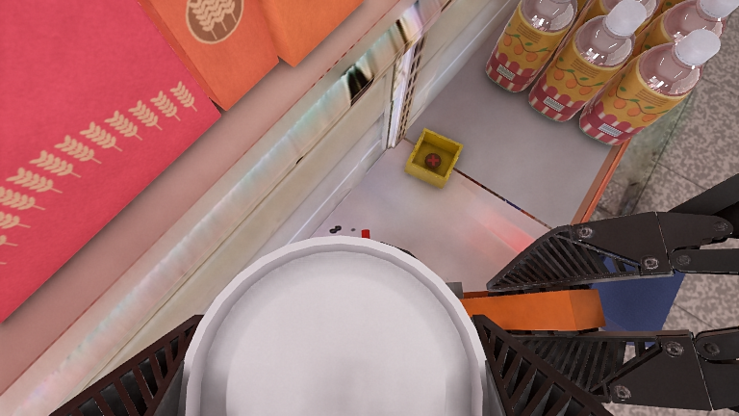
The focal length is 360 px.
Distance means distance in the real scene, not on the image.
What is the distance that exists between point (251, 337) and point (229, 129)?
28.4 cm

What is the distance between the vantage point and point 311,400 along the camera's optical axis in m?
0.073

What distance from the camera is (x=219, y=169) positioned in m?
0.313

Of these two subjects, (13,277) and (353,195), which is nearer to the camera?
(13,277)

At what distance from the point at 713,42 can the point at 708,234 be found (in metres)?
0.393

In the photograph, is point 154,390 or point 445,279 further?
point 445,279

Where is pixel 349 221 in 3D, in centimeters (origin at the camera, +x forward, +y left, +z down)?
(50.2, 2.7, 1.8)

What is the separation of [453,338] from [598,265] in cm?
10.8

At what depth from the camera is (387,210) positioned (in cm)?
50.6

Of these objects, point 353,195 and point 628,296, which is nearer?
point 353,195

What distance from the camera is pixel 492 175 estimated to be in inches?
20.56

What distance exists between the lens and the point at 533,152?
0.533m

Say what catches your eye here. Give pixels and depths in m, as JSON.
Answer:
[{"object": "large yellow label bottle", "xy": [605, 36], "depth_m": 0.415}]

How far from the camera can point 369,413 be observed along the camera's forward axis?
72 millimetres

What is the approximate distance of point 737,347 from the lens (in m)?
0.121

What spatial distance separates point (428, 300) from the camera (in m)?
0.079

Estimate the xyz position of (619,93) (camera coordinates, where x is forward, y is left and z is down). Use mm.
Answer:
(456, -316, -144)

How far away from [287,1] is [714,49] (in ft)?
1.433
